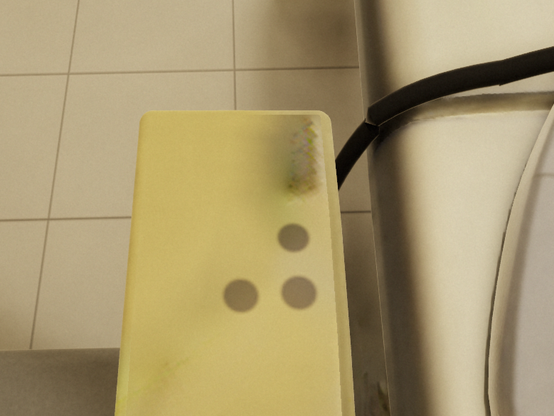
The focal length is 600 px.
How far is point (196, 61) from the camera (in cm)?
128.8
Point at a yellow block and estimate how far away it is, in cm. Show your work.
Pixel: (216, 397)
Edges: (122, 318), (348, 318)
Apparent size = 348 − 122 = 226 px
True size ≈ 4.2 cm
Depth = focal length × true size ÷ apparent size = 600 × 4.2 ÷ 226 = 11.2 cm
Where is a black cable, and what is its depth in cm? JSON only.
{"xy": [360, 137], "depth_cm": 19.4}
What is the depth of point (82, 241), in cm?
109.7
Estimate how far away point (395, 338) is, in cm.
16.8
